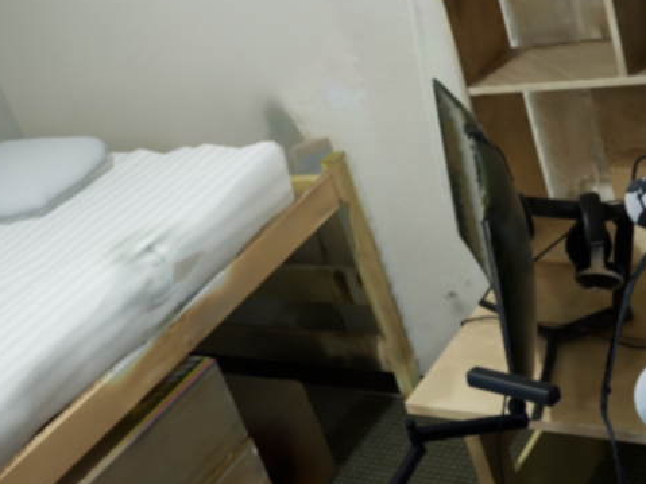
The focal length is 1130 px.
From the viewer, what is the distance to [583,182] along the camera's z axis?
2993 mm

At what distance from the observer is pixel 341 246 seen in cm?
362.7

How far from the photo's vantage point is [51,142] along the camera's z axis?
345.6cm

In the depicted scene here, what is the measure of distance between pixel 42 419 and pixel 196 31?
141.5 centimetres

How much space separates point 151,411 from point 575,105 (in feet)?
4.326

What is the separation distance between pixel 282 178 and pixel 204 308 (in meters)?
0.469

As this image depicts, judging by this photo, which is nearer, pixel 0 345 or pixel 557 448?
pixel 0 345

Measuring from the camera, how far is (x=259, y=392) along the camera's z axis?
3.460 meters

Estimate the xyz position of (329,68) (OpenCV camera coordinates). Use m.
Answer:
(0.020, -0.500, 3.258)

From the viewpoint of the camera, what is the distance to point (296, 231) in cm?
321.2

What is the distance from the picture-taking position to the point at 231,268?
2.999 metres

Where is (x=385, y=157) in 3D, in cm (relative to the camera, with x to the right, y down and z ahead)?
(18.3, -25.0, 332.4)

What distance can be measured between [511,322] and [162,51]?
1887 millimetres

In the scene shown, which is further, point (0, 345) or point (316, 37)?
point (316, 37)

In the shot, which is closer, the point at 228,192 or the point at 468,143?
the point at 468,143

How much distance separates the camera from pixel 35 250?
3.002m

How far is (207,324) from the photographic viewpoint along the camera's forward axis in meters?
2.929

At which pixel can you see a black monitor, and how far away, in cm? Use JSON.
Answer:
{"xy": [496, 235], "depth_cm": 200.7}
